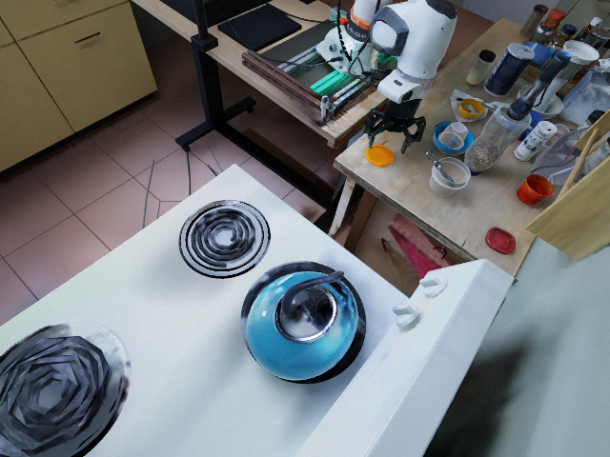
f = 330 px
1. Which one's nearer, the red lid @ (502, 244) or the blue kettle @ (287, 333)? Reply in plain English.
For the red lid @ (502, 244) versus the blue kettle @ (287, 333), closer to the camera is the blue kettle.
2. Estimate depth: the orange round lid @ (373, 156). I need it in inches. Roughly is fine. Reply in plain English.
Along the camera's viewing axis, the orange round lid @ (373, 156) is 36 inches out.
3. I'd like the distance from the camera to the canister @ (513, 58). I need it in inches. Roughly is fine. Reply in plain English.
In camera coordinates, the canister @ (513, 58) has a depth of 40 inches.
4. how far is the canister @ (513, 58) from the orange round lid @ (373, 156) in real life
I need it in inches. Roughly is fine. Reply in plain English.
distance from the orange round lid @ (373, 156) to the canister @ (513, 58) is roughly 22 inches
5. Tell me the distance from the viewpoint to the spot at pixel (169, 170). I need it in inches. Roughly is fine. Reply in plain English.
The distance between the lens and the spot at pixel (169, 170) is 77 inches.
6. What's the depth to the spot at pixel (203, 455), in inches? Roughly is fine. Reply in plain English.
The depth of the spot at pixel (203, 455) is 22 inches.
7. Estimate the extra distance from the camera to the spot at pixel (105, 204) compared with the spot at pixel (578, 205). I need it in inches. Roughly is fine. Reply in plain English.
From the viewpoint, the spot at pixel (105, 204) is farther than the spot at pixel (578, 205) by approximately 50 inches.
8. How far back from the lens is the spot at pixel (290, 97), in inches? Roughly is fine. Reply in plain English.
From the viewpoint of this photo, the spot at pixel (290, 97) is 43 inches away.
